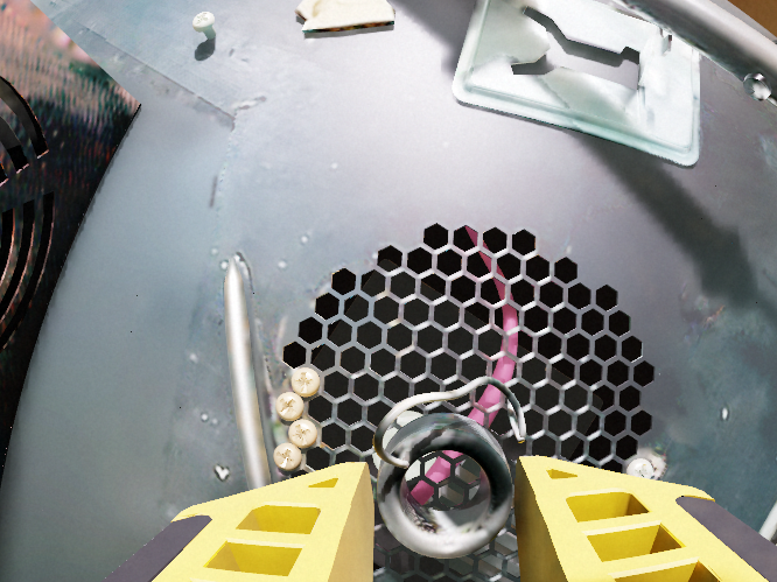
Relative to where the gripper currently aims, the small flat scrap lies 0.020 m left and 0.091 m up.
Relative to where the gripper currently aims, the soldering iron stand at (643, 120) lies 0.047 m right and 0.065 m up.
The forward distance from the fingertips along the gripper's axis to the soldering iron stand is 0.040 m.
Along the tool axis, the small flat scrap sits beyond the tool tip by 0.056 m.
